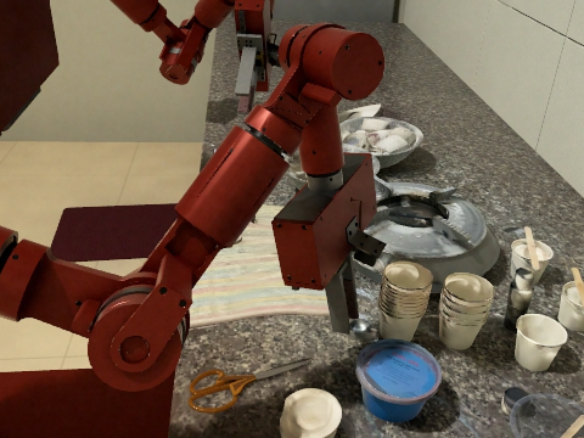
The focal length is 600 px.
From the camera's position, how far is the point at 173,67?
3.881 ft

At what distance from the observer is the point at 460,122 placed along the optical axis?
1370 millimetres

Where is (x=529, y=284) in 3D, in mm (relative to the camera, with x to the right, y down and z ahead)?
(287, 78, 707)

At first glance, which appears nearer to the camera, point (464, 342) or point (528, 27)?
point (464, 342)

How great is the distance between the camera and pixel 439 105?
1.47m

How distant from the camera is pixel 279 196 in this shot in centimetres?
102.8

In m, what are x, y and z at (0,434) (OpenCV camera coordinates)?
(-0.595, 0.442, 1.247)

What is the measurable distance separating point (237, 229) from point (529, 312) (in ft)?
1.53

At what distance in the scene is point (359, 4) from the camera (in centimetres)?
225.3

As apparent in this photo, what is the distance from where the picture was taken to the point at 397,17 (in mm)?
2345

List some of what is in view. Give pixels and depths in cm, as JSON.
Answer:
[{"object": "orange handled scissors", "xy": [236, 391], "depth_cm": 64.0}, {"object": "metal spoon", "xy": [363, 331], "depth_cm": 73.3}]

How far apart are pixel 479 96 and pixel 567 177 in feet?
1.56

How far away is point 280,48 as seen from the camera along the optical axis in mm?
537

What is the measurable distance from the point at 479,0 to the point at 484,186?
675 mm

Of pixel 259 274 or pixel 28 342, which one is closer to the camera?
pixel 259 274

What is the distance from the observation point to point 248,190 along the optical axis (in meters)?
0.49

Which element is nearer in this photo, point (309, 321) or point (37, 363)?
point (309, 321)

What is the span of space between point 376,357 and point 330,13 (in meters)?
1.88
